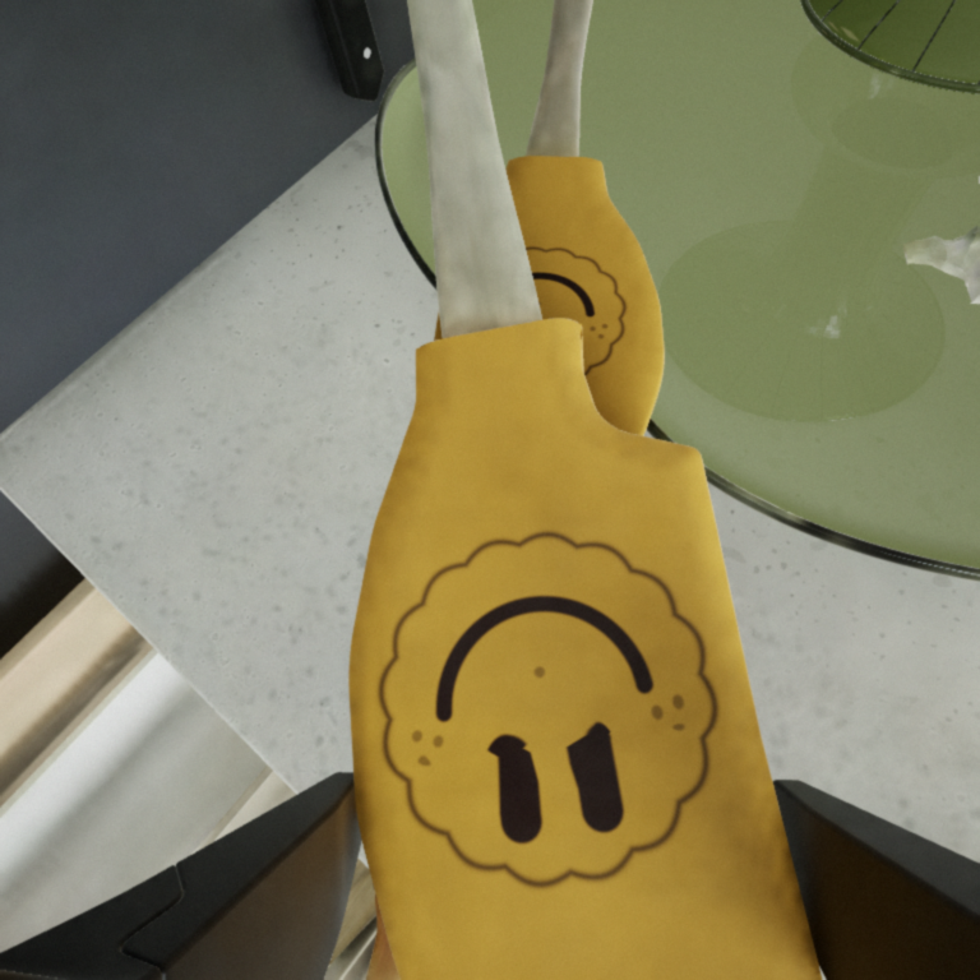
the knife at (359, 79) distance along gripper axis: 24 centimetres
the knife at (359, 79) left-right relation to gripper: Left
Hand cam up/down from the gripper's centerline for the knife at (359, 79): Up
